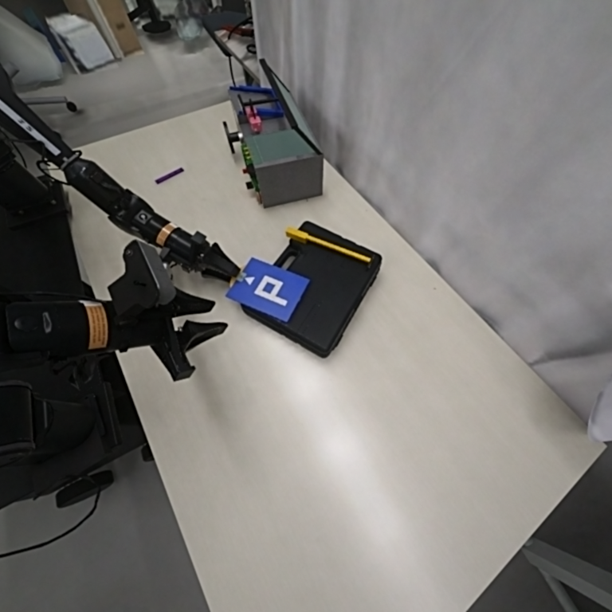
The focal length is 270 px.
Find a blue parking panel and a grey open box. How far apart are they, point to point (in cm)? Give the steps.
Blue parking panel: at (276, 289), depth ≈ 55.8 cm
Grey open box: at (285, 176), depth ≈ 67.2 cm
Difference in the image plane ≈ 28.8 cm
Depth difference = 67.2 - 55.8 = 11.4 cm
Distance = sqrt(difference in the image plane^2 + depth difference^2) = sqrt(28.8^2 + 11.4^2) = 31.0 cm
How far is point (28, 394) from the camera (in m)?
0.37
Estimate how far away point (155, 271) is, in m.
0.28
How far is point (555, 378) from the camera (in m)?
0.54
